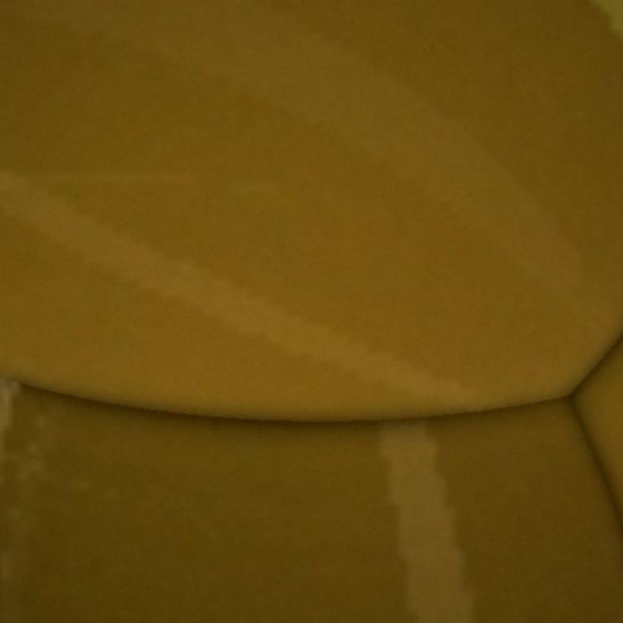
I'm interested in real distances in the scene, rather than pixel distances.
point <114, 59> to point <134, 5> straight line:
1.1cm.
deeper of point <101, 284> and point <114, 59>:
Point <101, 284>.
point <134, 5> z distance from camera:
3.3cm.
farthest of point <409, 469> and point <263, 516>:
Point <409, 469>.
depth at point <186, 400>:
11.3cm.
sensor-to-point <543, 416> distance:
14.4cm.
